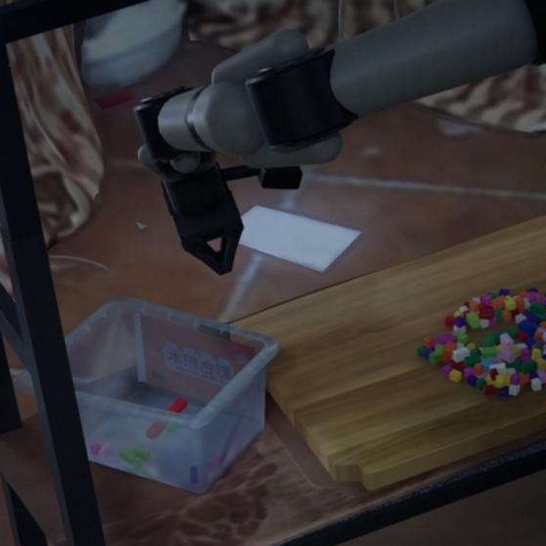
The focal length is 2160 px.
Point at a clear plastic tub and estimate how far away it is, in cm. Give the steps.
Position in the image: (224, 381)
Endpoints: (138, 474), (183, 311)
Size in pixels = √((183 - 138)² + (474 - 311)²) = 169 px
Physical size ≈ 18.0 cm
Depth = focal length × physical size / size in pixels = 2160 × 18.0 / 169 = 230.1 cm
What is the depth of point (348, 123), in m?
1.827
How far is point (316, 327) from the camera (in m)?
2.402
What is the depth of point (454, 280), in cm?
245.0
